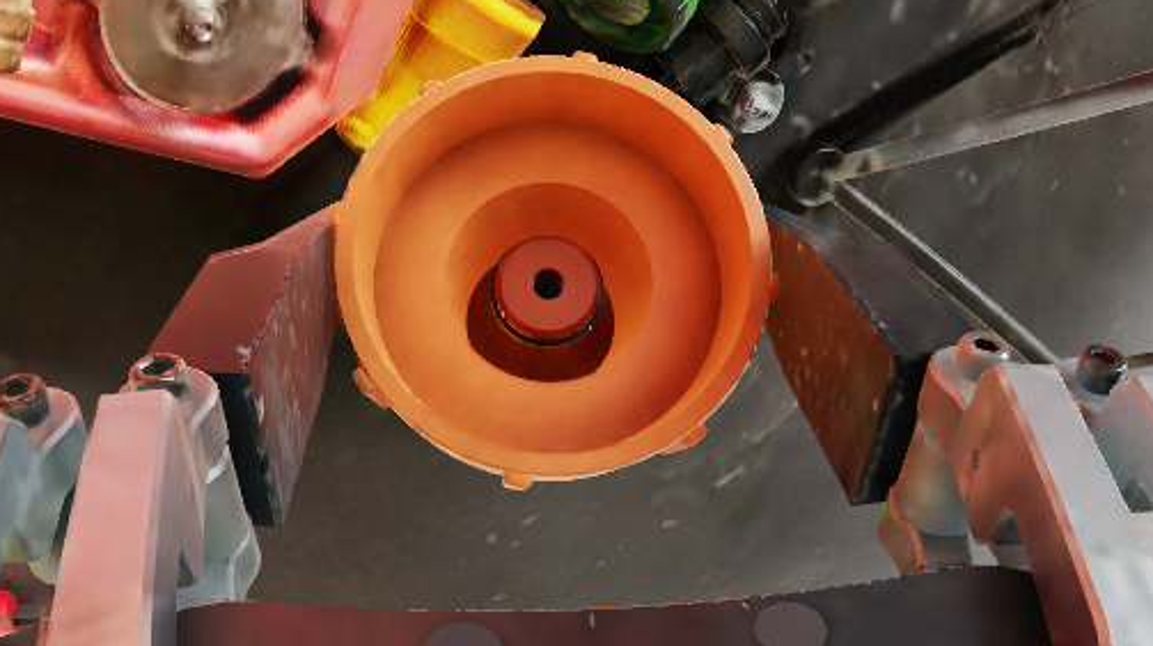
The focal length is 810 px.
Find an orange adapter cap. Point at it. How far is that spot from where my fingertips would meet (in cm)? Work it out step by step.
Where the fingertips would meet: at (543, 210), depth ~ 13.4 cm
Orange adapter cap: at (464, 253), depth ~ 13.4 cm
Forward = object depth - fingertip depth = 13.4 - 13.4 = 0.0 cm
Right of the fingertips ~ -1.3 cm
Down from the fingertips ~ 0.7 cm
Straight-line distance = sqrt(forward**2 + right**2 + down**2) = sqrt(0.0**2 + (-1.3)**2 + 0.7**2) = 1.5 cm
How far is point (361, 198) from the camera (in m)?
0.112
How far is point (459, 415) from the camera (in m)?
0.116
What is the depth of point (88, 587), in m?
0.038
